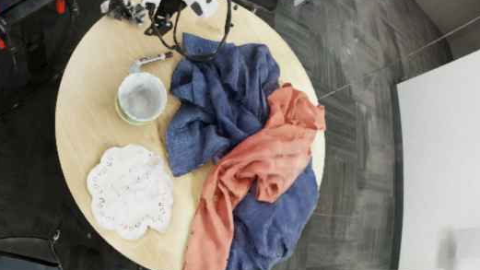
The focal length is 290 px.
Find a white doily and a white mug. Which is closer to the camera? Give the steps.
White doily: at (118, 209), depth ≈ 64.0 cm
White mug: at (134, 108), depth ≈ 73.3 cm
Comparison: 64.0 < 73.3
Closer to the camera: white doily
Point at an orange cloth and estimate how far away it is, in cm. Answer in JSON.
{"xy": [284, 131], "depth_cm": 81.4}
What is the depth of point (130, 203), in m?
0.653
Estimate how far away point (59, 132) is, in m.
0.638
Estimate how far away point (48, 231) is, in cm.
112.0
